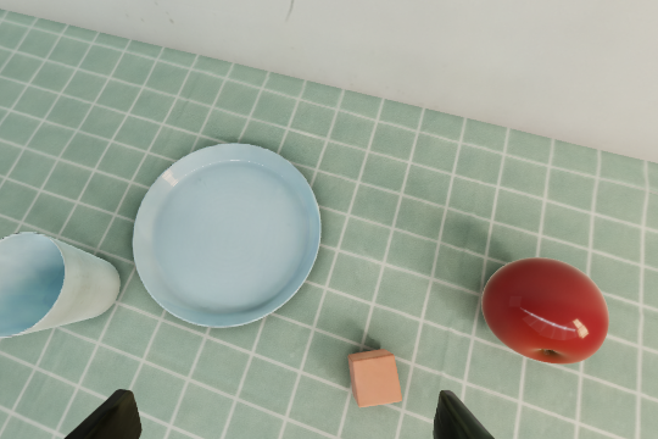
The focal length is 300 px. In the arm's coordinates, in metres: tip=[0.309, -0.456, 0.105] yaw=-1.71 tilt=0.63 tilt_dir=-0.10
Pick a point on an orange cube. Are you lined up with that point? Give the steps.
Orange cube: pixel (379, 377)
Spot straight below the gripper: (301, 342)
Error right in the picture ≈ 0.063 m
Error up in the picture ≈ -0.022 m
Picture right, in the arm's axes = (cos(yaw), sin(yaw)) = (cos(-1.71), sin(-1.71)) = (-0.139, -0.990)
Picture up, in the arm's axes = (-sin(yaw), cos(yaw)) = (0.990, -0.139)
Move = error right · picture right + error up · picture up = 0.063 · (-0.139, -0.990) + (-0.022) · (0.990, -0.139) = (-0.031, -0.059) m
Target = tip + move = (0.309, -0.456) + (-0.031, -0.059) = (0.278, -0.515) m
Length of the move = √((-0.031)² + (-0.059)²) = 0.067 m
Lined up (within 0.02 m)? 0.067 ≥ 0.02, so no
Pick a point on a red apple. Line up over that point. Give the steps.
Red apple: pixel (576, 317)
Spot straight below the gripper: (301, 342)
Error right in the picture ≈ 0.191 m
Error up in the picture ≈ 0.025 m
Picture right, in the arm's axes = (cos(yaw), sin(yaw)) = (cos(-1.71), sin(-1.71)) = (-0.139, -0.990)
Picture up, in the arm's axes = (-sin(yaw), cos(yaw)) = (0.990, -0.139)
Move = error right · picture right + error up · picture up = 0.191 · (-0.139, -0.990) + 0.025 · (0.990, -0.139) = (-0.002, -0.193) m
Target = tip + move = (0.309, -0.456) + (-0.002, -0.193) = (0.307, -0.649) m
Length of the move = √((-0.002)² + (-0.193)²) = 0.193 m
Already lined up (within 0.02 m)? 0.193 ≥ 0.02, so no
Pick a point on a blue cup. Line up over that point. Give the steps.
Blue cup: pixel (17, 272)
Spot straight below the gripper: (301, 342)
Error right in the picture ≈ -0.237 m
Error up in the picture ≈ 0.061 m
Picture right, in the arm's axes = (cos(yaw), sin(yaw)) = (cos(-1.71), sin(-1.71)) = (-0.139, -0.990)
Picture up, in the arm's axes = (-sin(yaw), cos(yaw)) = (0.990, -0.139)
Move = error right · picture right + error up · picture up = -0.237 · (-0.139, -0.990) + 0.061 · (0.990, -0.139) = (0.093, 0.226) m
Target = tip + move = (0.309, -0.456) + (0.093, 0.226) = (0.402, -0.230) m
Length of the move = √(0.093² + 0.226²) = 0.244 m
Already lined up (within 0.02 m)? 0.244 ≥ 0.02, so no
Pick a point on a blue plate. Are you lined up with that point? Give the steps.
Blue plate: pixel (227, 271)
Spot straight below the gripper: (301, 342)
Error right in the picture ≈ -0.073 m
Error up in the picture ≈ 0.066 m
Picture right, in the arm's axes = (cos(yaw), sin(yaw)) = (cos(-1.71), sin(-1.71)) = (-0.139, -0.990)
Picture up, in the arm's axes = (-sin(yaw), cos(yaw)) = (0.990, -0.139)
Move = error right · picture right + error up · picture up = -0.073 · (-0.139, -0.990) + 0.066 · (0.990, -0.139) = (0.075, 0.063) m
Target = tip + move = (0.309, -0.456) + (0.075, 0.063) = (0.384, -0.393) m
Length of the move = √(0.075² + 0.063²) = 0.098 m
Lined up (within 0.02 m)? 0.098 ≥ 0.02, so no
